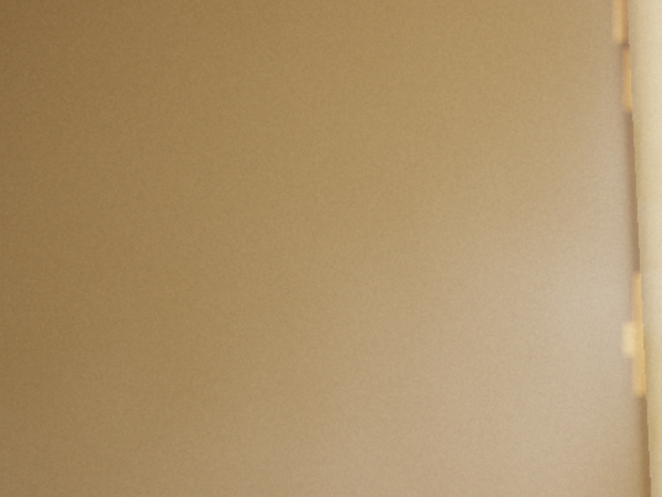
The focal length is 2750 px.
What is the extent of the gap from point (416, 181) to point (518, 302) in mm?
59

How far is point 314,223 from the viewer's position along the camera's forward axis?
15.50 inches

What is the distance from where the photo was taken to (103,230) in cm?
32.9

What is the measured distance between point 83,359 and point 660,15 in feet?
0.829

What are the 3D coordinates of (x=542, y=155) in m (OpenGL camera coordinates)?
(0.039, 0.017, -0.501)

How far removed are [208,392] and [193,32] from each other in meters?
0.047

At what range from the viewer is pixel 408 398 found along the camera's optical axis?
1.419ft

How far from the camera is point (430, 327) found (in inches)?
17.41

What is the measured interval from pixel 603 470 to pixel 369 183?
0.478 ft

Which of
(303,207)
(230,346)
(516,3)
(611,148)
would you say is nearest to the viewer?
(230,346)

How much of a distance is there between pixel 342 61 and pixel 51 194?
9.7cm

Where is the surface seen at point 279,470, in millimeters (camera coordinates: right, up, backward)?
(-7, -31, -382)

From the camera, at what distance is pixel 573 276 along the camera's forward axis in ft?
1.709

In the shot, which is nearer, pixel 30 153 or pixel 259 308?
pixel 30 153

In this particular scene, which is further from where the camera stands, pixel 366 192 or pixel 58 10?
pixel 366 192

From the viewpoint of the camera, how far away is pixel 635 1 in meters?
0.552

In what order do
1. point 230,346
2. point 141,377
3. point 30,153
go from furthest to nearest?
point 230,346
point 141,377
point 30,153

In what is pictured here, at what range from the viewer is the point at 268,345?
378mm

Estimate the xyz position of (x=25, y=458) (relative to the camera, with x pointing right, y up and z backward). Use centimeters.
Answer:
(-3.4, -2.4, -31.0)

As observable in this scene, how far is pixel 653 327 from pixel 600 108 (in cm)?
5.3

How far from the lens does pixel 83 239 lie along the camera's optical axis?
32.4cm

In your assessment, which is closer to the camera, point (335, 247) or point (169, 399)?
point (169, 399)

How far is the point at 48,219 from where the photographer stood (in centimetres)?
31.5
